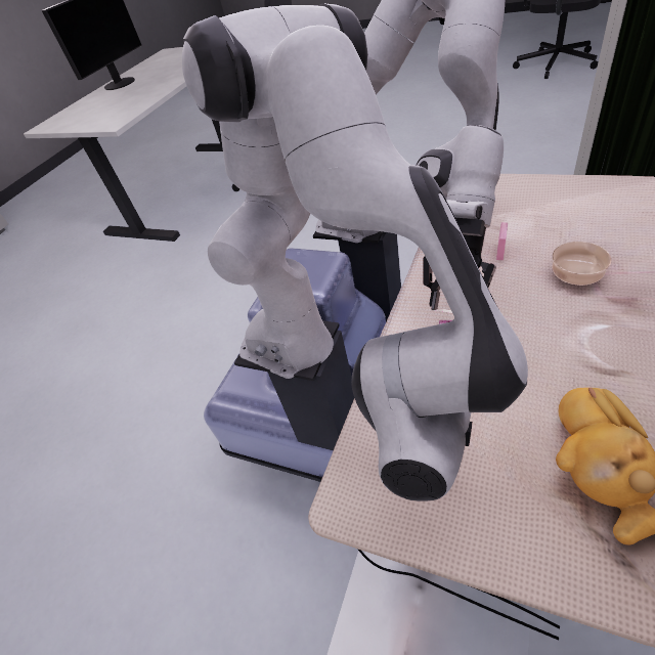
Question: is the spot at pixel x=341, y=475 closer than 50 centimetres to the camera
Answer: No.

Question: At what distance from the camera does the beige bowl seen at x=579, y=271 appear in centimetres? Leave out the unit.
Answer: 106.8

Question: Need depth of the yellow plush toy seen at x=603, y=445 from the camera. Give it in centimetres. Leave out the unit.
Answer: 68.4

